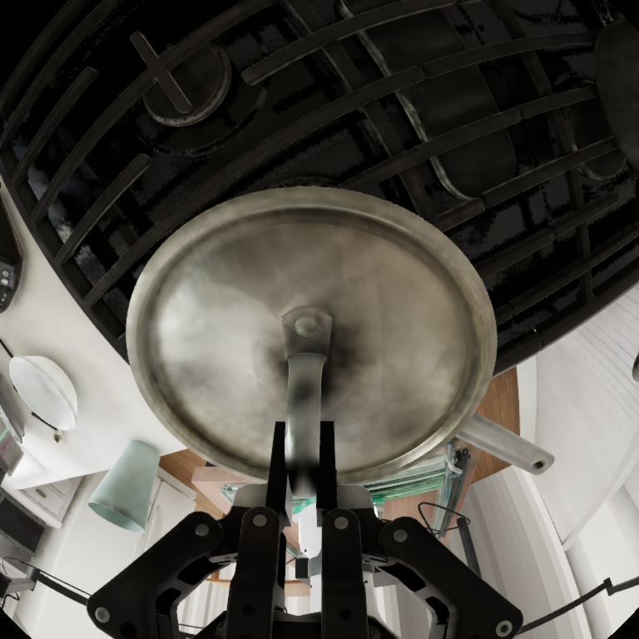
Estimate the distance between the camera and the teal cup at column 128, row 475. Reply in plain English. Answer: The teal cup at column 128, row 475 sits about 305 mm away.
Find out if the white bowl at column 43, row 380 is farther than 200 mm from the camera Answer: yes
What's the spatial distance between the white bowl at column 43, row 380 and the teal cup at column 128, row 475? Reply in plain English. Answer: My estimate is 205 mm.
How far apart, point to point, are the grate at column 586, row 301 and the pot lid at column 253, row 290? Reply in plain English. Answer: Looks like 318 mm.
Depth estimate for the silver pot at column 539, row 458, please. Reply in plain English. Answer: Roughly 174 mm.
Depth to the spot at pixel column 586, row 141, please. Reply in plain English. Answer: Its depth is about 169 mm.
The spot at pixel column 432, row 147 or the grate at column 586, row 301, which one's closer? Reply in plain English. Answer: The nearer one is the spot at pixel column 432, row 147.
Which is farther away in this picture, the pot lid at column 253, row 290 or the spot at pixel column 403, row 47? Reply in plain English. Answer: I think the spot at pixel column 403, row 47.
